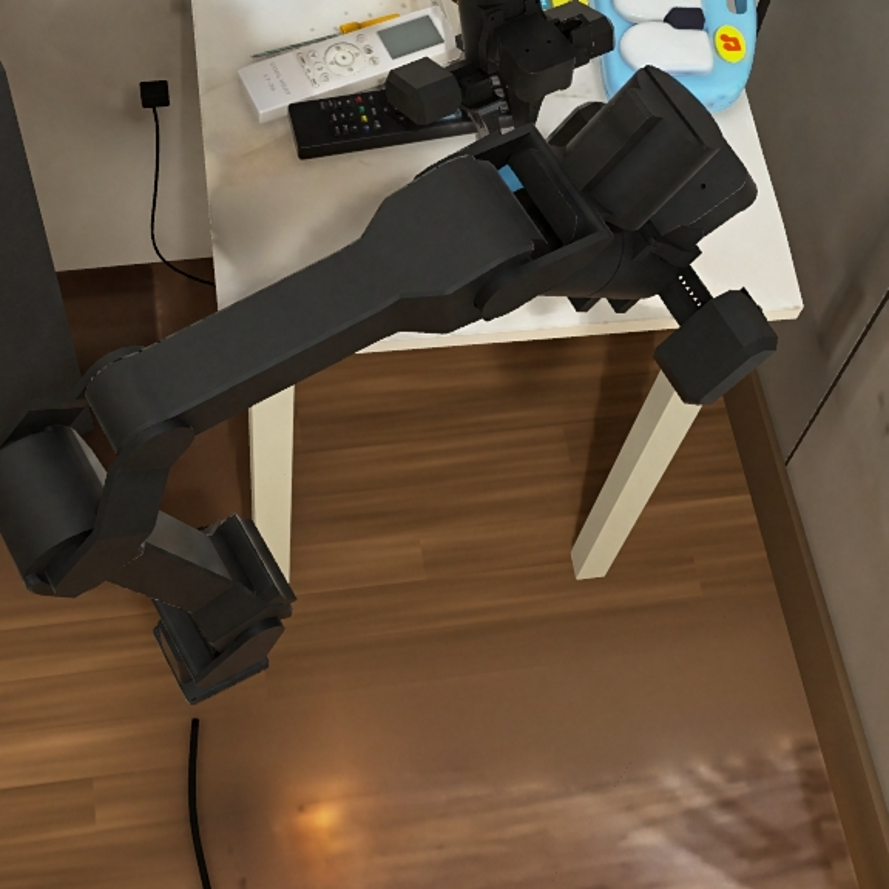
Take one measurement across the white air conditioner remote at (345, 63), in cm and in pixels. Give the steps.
Physical span ≈ 19.5 cm
Edges: (246, 97), (451, 28)
Apparent span = √((451 − 246)² + (97 − 28)²) = 216 px
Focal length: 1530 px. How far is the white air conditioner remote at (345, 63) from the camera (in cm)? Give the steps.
Distance = focal length × physical span / apparent span = 1530 × 19.5 / 216 = 138.1 cm
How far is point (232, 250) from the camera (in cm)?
125.5
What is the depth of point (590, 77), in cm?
135.8
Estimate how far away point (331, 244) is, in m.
1.264
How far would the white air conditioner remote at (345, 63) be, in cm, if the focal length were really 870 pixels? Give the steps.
Distance = focal length × physical span / apparent span = 870 × 19.5 / 216 = 78.5 cm
